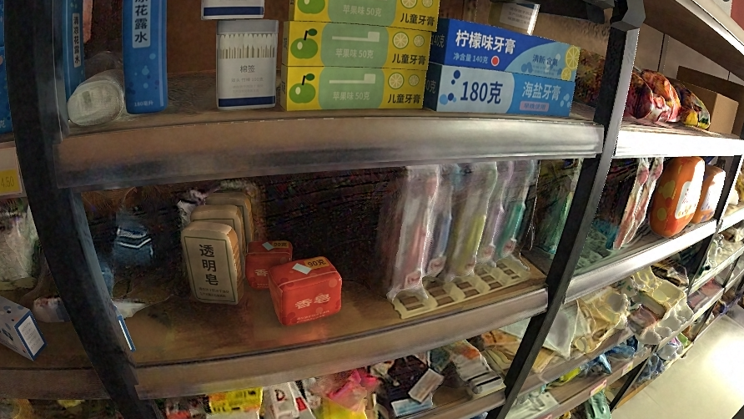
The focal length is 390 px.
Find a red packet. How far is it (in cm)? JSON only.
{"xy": [302, 297], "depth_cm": 45.4}
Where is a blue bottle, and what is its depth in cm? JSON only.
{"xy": [148, 7], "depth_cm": 26.8}
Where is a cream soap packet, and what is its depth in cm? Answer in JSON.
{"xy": [214, 250], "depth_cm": 44.5}
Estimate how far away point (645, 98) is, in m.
0.528
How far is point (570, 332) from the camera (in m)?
0.793
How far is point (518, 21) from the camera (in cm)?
31.3
